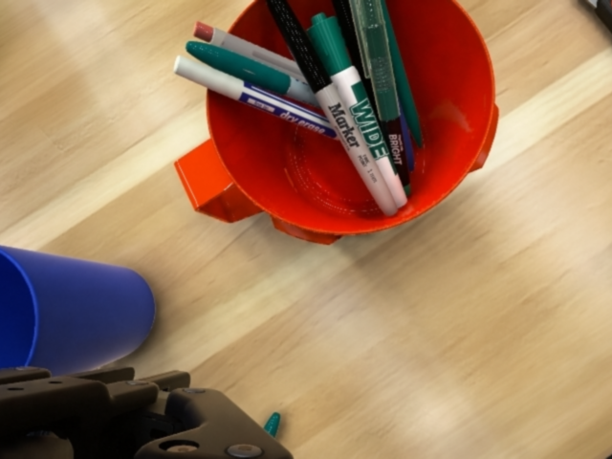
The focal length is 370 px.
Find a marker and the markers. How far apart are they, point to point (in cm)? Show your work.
Marker: pixel (320, 123), depth ≈ 20.9 cm
Markers: pixel (352, 78), depth ≈ 19.9 cm
Gap in the image plane ≈ 2.8 cm
Depth gap = 20.9 − 19.9 = 1.0 cm
Straight-line distance = √(gap in the image plane² + depth gap²) = √(2.8² + 1.0²) = 3.0 cm
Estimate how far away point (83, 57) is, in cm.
28.2
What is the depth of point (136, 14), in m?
0.28
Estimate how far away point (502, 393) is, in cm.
22.9
